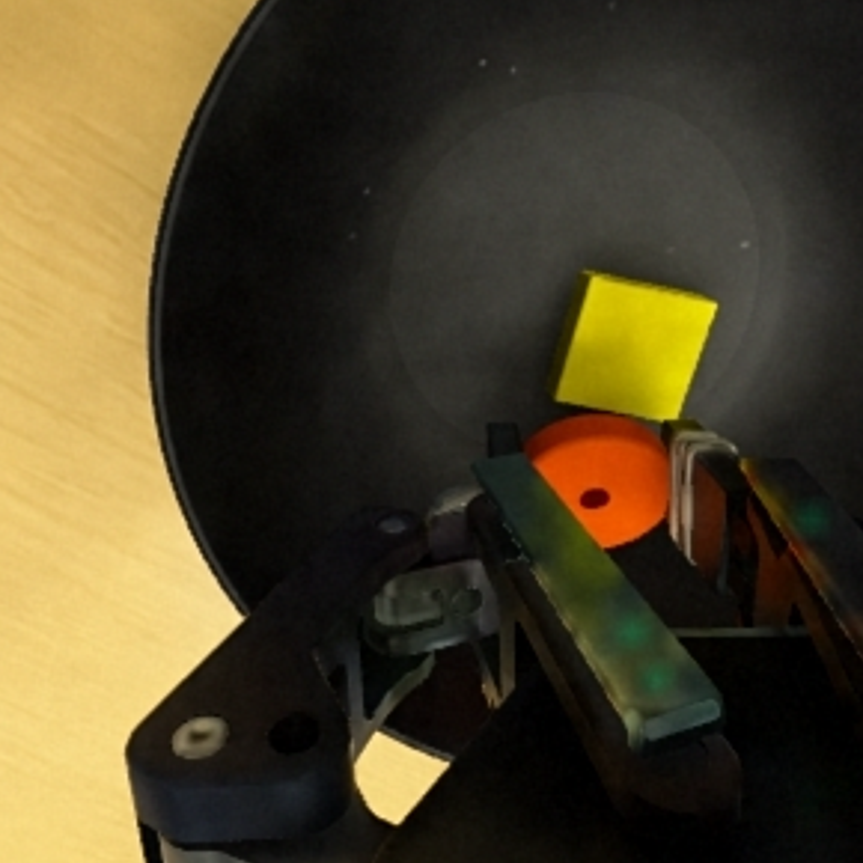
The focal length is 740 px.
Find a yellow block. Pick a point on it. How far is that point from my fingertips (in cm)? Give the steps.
Where the fingertips would meet: at (587, 461), depth: about 17.0 cm
Yellow block: at (650, 364), depth: about 17.6 cm
Ahead = object depth - fingertip depth = 17.6 - 17.0 = 0.6 cm
Right of the fingertips: about 1.7 cm
Down from the fingertips: about -2.2 cm
Straight-line distance = sqrt(ahead^2 + right^2 + down^2) = sqrt(0.6^2 + 1.7^2 + (-2.2)^2) = 2.8 cm
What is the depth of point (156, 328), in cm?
11.2
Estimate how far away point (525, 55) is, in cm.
16.1
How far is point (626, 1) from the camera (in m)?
0.154
